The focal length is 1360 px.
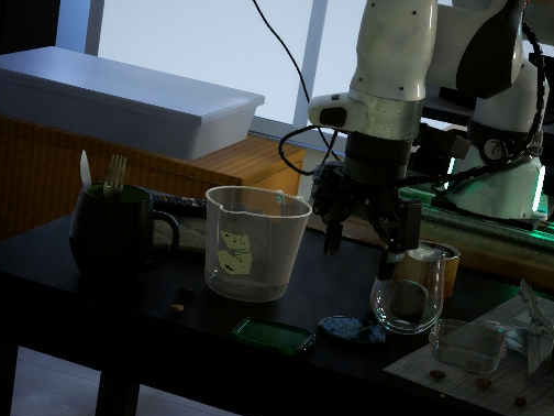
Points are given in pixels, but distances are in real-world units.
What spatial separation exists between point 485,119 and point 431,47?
64.6cm

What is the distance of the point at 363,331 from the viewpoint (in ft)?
5.444

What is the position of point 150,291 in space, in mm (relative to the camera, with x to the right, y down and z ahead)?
(-158, 103, 1697)

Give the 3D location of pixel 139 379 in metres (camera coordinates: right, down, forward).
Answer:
(-0.167, 0.207, 1.651)

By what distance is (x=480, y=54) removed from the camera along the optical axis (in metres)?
1.566

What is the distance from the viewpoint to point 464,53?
1.574m

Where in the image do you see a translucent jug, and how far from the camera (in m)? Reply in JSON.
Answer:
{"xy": [236, 252], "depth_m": 1.680}

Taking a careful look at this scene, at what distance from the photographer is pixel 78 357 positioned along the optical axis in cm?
167.6

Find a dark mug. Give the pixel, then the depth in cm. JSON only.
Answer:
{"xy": [118, 232], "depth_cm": 166.5}

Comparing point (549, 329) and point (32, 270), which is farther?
point (32, 270)

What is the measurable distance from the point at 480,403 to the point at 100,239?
1.642ft

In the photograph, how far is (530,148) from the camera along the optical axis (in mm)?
2166

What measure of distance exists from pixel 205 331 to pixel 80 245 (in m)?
0.205

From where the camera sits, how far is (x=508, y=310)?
1845 millimetres

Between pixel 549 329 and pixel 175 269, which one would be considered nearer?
pixel 549 329

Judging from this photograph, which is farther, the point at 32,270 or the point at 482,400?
the point at 32,270

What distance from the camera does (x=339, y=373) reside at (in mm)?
1540

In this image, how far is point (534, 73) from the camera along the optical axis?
84.77 inches

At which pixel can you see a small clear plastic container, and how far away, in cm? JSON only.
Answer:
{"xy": [451, 348], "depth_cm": 159.2}

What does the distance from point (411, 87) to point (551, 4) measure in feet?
2.002
